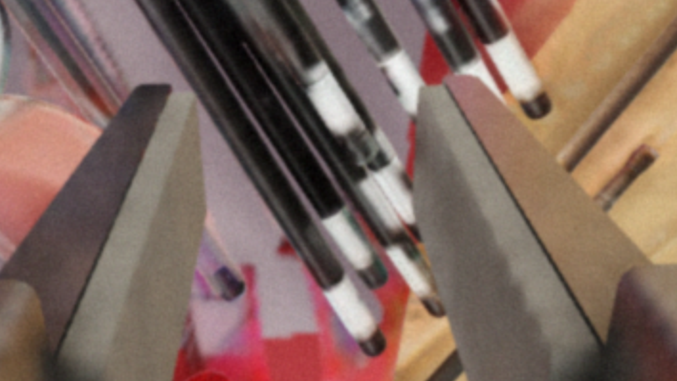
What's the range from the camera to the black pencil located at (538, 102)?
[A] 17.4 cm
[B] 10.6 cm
A
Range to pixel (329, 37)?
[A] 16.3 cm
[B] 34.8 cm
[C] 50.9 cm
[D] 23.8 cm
A
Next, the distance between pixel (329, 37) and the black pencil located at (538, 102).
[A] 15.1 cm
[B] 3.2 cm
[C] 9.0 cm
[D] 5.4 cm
D
